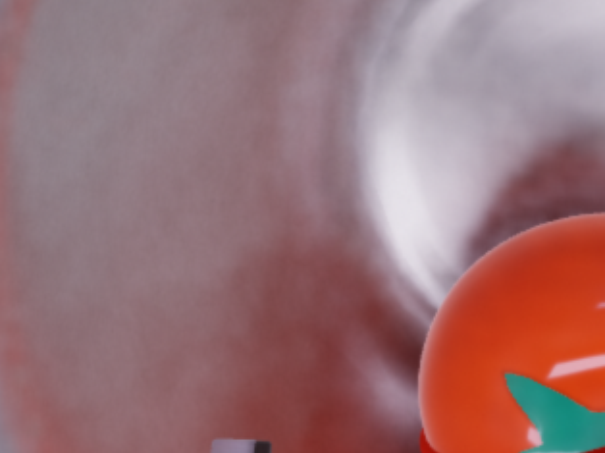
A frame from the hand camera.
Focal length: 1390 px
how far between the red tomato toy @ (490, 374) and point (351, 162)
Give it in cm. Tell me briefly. It's about 5.2 centimetres.
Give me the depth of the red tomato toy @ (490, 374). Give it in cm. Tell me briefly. 20.3 centimetres from the camera.
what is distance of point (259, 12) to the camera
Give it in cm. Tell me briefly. 21.9 centimetres.
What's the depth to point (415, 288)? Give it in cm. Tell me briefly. Maybe 24.4 centimetres.
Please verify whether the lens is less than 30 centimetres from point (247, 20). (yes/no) yes
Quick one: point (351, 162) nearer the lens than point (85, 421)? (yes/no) no
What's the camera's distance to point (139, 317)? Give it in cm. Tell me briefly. 20.9 centimetres, roughly.
